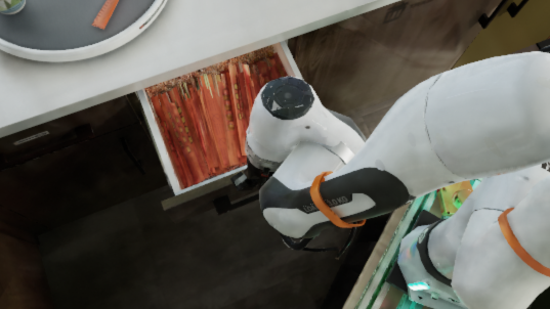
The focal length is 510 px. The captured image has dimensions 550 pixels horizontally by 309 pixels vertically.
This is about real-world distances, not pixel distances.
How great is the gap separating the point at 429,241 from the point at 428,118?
19.02 inches

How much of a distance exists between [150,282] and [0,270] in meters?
0.521

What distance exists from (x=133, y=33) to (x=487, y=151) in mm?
813

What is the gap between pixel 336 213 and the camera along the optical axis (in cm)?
58.5

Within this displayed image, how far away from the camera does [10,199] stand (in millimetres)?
1320

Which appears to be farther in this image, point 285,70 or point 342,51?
point 342,51

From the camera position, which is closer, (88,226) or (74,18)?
(74,18)

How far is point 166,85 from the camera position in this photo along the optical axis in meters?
1.168

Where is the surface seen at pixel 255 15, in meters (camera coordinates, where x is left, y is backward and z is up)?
(0.042, -1.093, 0.301)

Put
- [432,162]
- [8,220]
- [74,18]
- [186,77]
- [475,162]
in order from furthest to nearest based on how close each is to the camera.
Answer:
[8,220], [186,77], [74,18], [432,162], [475,162]

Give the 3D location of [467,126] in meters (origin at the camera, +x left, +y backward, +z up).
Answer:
(-0.163, -0.425, 0.024)

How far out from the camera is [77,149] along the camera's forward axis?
1.215 metres

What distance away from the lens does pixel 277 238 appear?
1805mm

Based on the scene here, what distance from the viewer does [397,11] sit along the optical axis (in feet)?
4.020

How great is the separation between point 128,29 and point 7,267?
2.532ft

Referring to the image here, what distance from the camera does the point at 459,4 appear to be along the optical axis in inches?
52.45

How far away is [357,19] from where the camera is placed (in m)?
1.181
